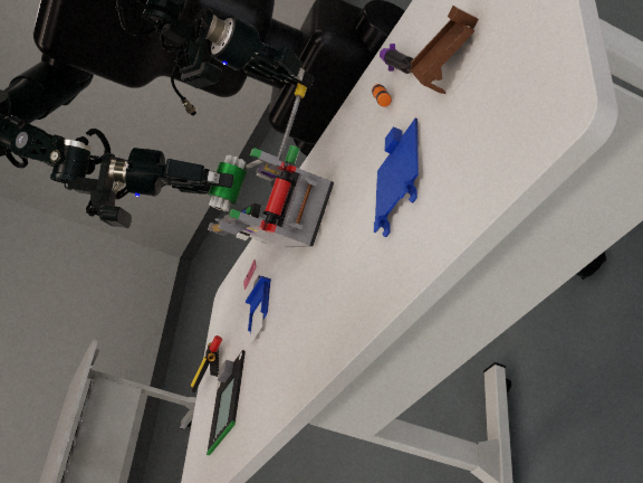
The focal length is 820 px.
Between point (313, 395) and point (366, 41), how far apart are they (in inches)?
29.24

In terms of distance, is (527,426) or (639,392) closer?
(639,392)

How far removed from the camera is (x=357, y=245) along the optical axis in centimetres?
115.5

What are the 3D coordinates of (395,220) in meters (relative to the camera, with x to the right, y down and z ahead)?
(0.095, -0.026, 1.055)

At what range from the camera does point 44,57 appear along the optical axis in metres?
1.65

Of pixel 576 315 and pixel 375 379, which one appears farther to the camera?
pixel 576 315

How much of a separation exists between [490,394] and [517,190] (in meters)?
1.31

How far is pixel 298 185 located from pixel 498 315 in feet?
1.31

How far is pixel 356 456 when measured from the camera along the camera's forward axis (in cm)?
272.5

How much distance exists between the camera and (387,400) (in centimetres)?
162.2

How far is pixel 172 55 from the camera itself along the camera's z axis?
1.57 meters

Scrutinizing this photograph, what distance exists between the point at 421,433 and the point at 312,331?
72.4 cm

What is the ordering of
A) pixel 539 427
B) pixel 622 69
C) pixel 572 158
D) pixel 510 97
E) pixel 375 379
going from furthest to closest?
1. pixel 539 427
2. pixel 375 379
3. pixel 622 69
4. pixel 510 97
5. pixel 572 158

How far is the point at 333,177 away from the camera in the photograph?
1382 millimetres

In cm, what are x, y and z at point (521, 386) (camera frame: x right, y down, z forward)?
(48.8, 35.3, 198.9)

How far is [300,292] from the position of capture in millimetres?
1327

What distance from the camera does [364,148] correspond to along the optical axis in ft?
4.20
